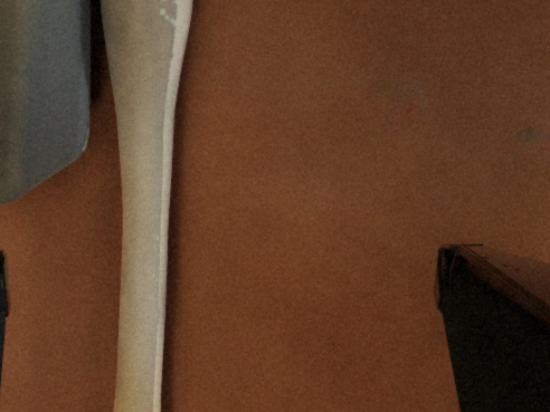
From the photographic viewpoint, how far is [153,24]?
111 millimetres

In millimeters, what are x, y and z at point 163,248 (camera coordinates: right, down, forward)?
(-12, 4, 130)

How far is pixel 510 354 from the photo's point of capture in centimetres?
8.4

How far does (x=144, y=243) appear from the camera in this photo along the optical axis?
128 millimetres

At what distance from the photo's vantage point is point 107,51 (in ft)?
0.377

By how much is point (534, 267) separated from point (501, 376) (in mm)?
10

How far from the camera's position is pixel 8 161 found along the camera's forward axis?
4.32 inches

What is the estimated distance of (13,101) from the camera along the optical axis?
10.7 cm

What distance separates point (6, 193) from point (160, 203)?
0.019 metres

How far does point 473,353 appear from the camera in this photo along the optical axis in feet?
0.304

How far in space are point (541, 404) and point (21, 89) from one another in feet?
0.175

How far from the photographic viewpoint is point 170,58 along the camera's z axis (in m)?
0.115

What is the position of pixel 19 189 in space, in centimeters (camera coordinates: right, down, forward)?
(-2.3, -0.2, 11.2)

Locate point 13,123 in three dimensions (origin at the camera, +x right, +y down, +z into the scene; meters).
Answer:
(-0.023, -0.007, 0.108)

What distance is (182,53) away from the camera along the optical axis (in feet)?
0.384

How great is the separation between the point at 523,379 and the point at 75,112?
0.177 feet
